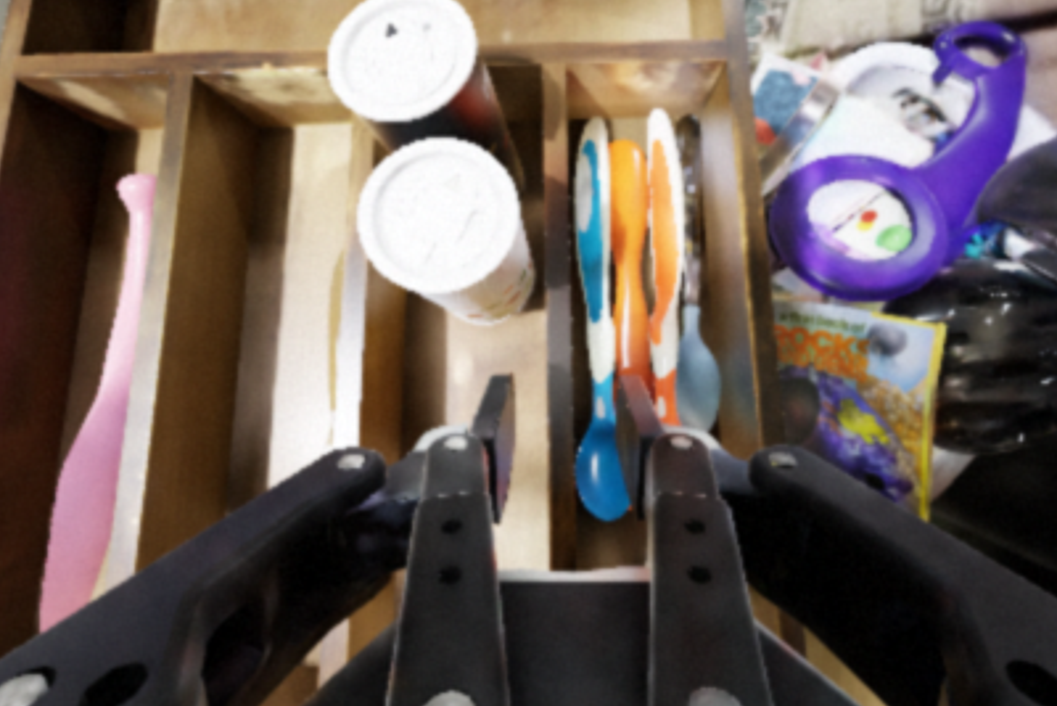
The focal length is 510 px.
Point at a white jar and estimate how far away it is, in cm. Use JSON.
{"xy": [463, 223], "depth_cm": 13.2}
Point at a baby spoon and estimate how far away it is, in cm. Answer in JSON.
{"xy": [598, 498], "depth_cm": 19.1}
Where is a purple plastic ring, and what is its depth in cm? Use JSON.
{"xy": [931, 218], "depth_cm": 55.5}
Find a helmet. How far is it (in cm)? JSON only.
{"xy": [1018, 337], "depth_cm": 48.2}
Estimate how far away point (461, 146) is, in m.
0.136
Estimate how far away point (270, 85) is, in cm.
20.0
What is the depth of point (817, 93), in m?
0.667
